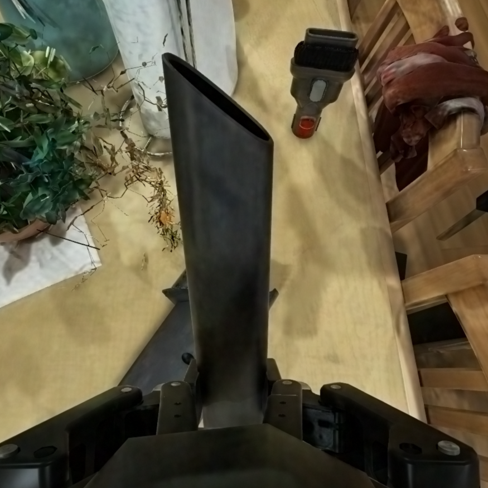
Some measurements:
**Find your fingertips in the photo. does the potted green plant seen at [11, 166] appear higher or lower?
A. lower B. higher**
B

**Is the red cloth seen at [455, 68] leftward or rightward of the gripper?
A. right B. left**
A

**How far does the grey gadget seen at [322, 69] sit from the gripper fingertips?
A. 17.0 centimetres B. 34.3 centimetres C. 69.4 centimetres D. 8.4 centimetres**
B

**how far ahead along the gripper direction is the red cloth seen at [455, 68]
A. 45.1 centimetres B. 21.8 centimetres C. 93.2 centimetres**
B

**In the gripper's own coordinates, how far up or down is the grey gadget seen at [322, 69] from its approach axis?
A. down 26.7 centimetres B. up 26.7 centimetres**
B

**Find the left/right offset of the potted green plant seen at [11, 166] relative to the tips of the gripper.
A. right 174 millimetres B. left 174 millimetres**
B

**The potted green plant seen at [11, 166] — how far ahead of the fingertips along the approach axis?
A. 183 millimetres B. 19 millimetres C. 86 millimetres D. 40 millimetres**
C

